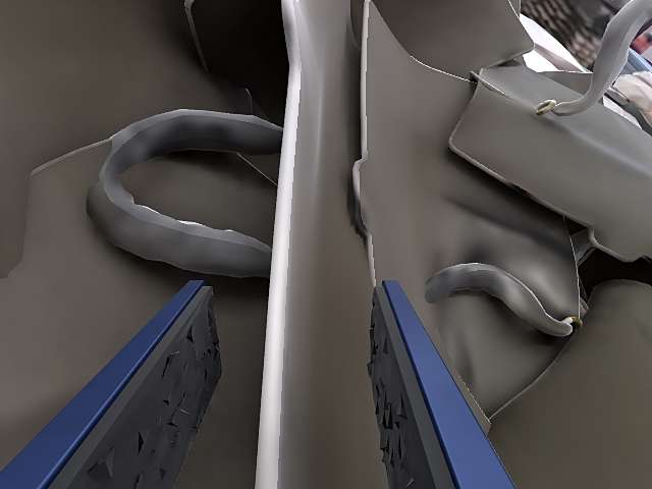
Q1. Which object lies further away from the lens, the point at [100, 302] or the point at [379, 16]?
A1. point at [379, 16]

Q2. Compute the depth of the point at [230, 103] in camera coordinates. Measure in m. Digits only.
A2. 0.217

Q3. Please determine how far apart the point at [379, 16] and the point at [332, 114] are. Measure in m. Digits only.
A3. 0.099

